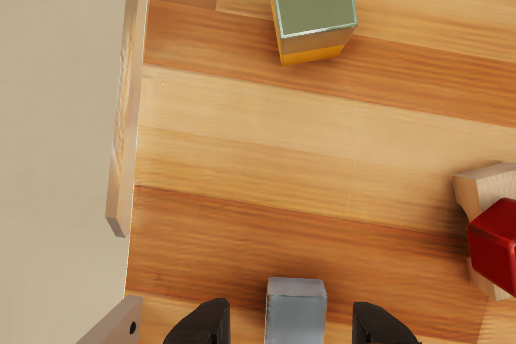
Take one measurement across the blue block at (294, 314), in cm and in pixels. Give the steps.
Physical span ≈ 2.9 cm
Opposite edges: (266, 313), (325, 316)
Span in pixels = √((325 − 266)² + (316 − 313)²) = 59 px
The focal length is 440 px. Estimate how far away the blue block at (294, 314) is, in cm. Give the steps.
Depth = focal length × physical span / span in pixels = 440 × 2.9 / 59 = 21.6 cm
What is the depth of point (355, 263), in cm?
23.9
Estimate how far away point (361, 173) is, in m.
0.23
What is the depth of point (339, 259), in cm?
23.8
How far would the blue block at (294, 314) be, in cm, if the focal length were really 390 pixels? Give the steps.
Depth = focal length × physical span / span in pixels = 390 × 2.9 / 59 = 19.2 cm
